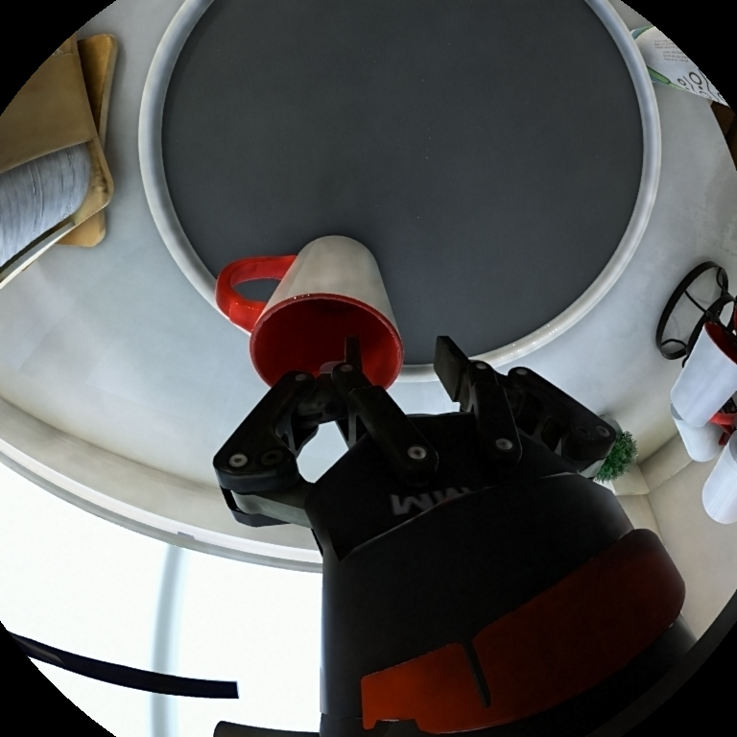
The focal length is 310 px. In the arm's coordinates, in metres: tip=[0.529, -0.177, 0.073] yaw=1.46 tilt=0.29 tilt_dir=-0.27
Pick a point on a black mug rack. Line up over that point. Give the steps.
Black mug rack: pixel (711, 314)
Going straight down, the gripper lands at: (394, 340)
Gap right in the image: about 0.437 m
Gap up in the image: about 0.037 m
Image right, in the arm's axes = (cos(yaw), sin(yaw)) = (cos(1.46), sin(1.46)) = (0.111, 0.994)
Image up, in the arm's axes = (-sin(yaw), cos(yaw)) = (-0.994, 0.111)
Move = gap right * image right + gap up * image up = 0.437 * (0.111, 0.994) + 0.037 * (-0.994, 0.111) = (0.012, 0.438) m
New position = tip + move = (0.529, -0.177) + (0.012, 0.438) = (0.541, 0.261) m
Length of the move = sqrt(0.012^2 + 0.438^2) = 0.438 m
Lined up to begin with (within 0.02 m)? 0.438 >= 0.02, so no
